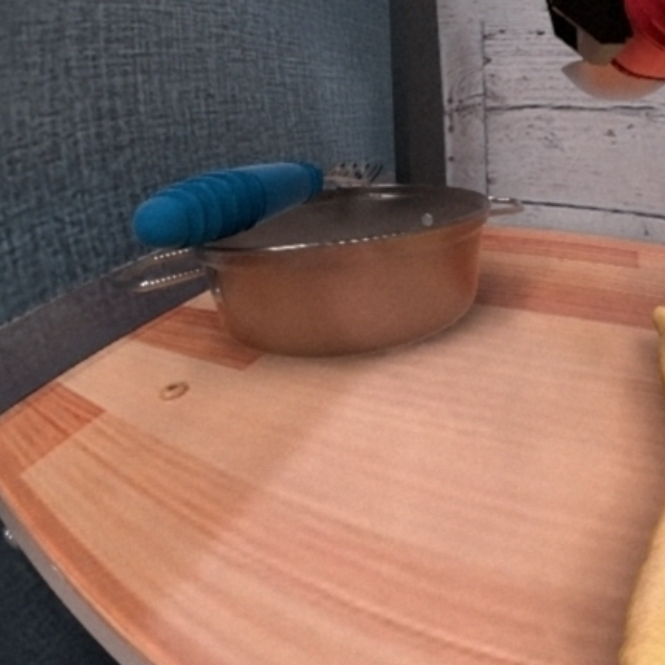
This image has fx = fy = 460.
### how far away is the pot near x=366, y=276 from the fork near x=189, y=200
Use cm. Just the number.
4.7

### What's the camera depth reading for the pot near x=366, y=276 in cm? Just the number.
11.1

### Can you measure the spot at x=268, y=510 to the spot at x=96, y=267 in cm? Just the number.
12.2

